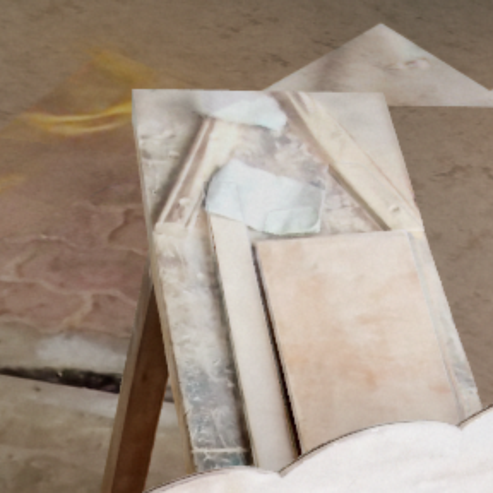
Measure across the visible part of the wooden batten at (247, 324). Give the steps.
Real size ≈ 4.1 cm
Edge pixels: (227, 329), (266, 321)
Apparent size = √((266 − 227)² + (329 − 321)²) = 40 px
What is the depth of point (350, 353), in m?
2.20
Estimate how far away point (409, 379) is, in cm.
217.9
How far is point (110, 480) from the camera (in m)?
2.65
